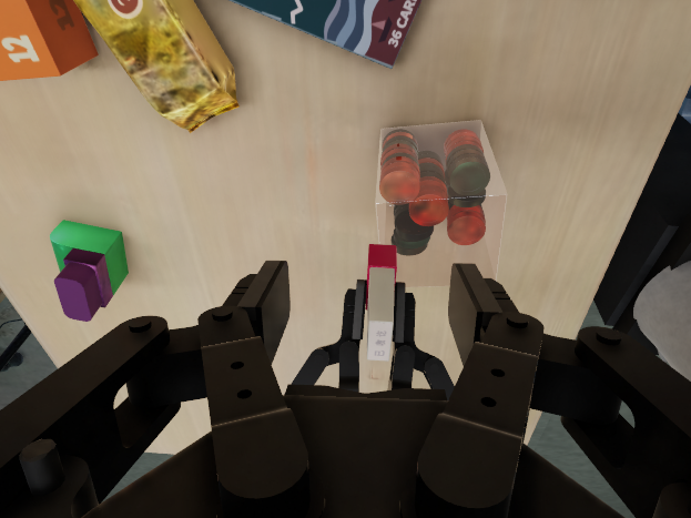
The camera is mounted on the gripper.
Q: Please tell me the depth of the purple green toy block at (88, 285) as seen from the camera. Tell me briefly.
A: Depth: 442 mm.
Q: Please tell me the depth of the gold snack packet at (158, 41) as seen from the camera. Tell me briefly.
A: Depth: 315 mm.
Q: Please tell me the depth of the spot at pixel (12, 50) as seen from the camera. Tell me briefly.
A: Depth: 319 mm.
